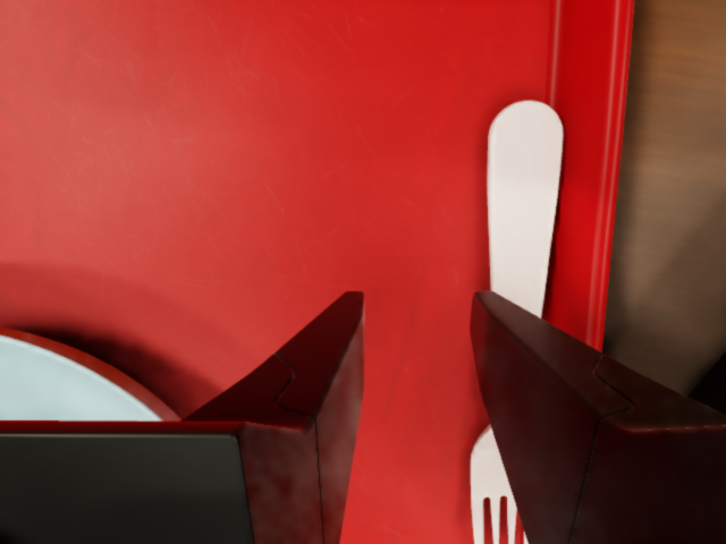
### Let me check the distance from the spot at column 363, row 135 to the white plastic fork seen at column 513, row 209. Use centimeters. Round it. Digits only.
5

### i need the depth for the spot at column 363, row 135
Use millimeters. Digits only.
154

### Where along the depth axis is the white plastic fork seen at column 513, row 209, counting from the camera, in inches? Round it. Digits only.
6

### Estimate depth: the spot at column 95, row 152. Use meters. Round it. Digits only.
0.16

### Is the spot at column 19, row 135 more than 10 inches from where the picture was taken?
No.

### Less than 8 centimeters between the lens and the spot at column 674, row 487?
Yes.

